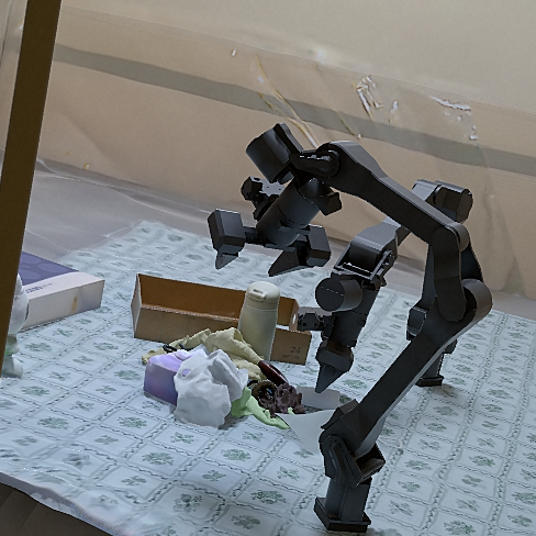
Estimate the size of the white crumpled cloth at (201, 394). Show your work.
Real size ~ 13.5 cm
Edges: (182, 423), (227, 356)
Size in the image = sqrt((227 - 182)**2 + (423 - 356)**2) = 81 px
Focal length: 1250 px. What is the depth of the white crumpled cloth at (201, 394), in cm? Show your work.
Depth = focal length * real size / size in the image = 1250 * 13.5 / 81 = 208.3 cm
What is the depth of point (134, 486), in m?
1.736
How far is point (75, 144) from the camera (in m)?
3.697
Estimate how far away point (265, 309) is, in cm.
220.9
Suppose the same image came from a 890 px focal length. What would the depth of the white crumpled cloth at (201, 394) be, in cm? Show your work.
Depth = focal length * real size / size in the image = 890 * 13.5 / 81 = 148.3 cm
